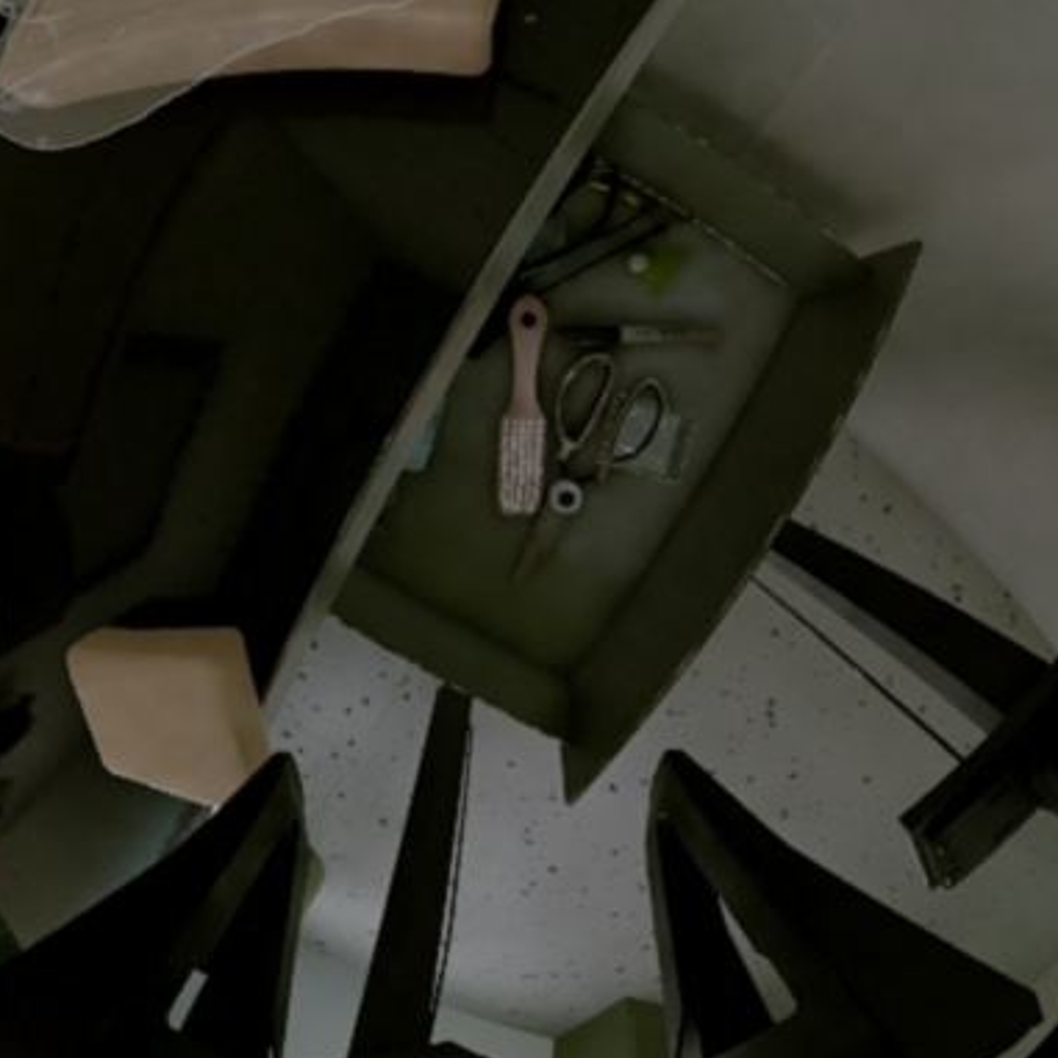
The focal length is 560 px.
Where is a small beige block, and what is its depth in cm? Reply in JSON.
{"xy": [129, 695], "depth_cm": 11.7}
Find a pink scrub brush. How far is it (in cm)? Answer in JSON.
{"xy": [526, 429], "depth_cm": 39.6}
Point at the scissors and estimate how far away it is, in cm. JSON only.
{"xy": [553, 515], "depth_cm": 40.8}
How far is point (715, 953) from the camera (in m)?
0.07
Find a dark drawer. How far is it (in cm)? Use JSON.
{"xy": [770, 370], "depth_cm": 36.5}
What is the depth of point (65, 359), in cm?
12.0
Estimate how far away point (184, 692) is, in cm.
11.4
